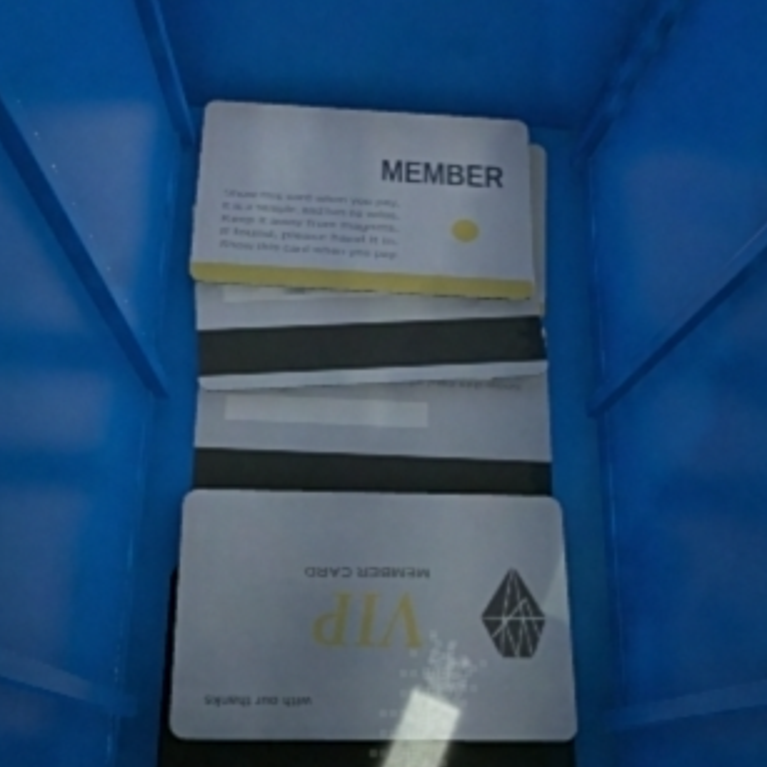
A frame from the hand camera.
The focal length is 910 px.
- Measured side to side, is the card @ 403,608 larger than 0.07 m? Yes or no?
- No.
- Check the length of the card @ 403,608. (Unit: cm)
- 8.5 cm.
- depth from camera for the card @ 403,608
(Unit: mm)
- 200 mm.
